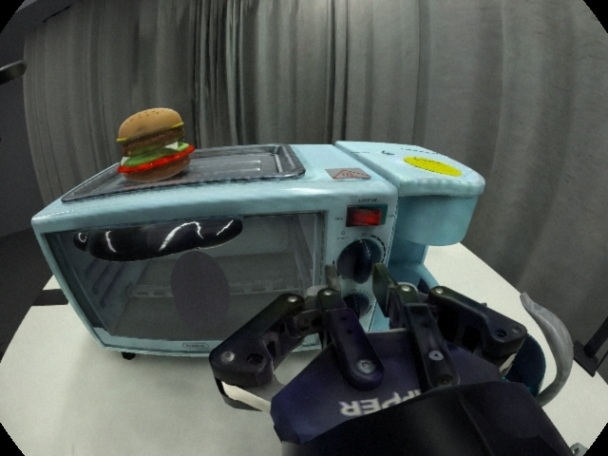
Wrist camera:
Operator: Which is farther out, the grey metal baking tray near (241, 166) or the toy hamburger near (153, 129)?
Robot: The grey metal baking tray
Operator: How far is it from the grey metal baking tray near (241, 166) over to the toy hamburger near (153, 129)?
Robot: 9.4 centimetres
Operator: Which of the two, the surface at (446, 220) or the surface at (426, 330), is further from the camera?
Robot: The surface at (446, 220)
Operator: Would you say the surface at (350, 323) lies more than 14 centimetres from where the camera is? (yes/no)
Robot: No
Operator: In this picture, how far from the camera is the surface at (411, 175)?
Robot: 17.6 centimetres
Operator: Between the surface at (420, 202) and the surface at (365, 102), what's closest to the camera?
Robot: The surface at (420, 202)
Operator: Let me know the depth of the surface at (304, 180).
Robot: 17.3 centimetres
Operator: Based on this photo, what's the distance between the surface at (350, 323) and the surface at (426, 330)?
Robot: 3.0 centimetres
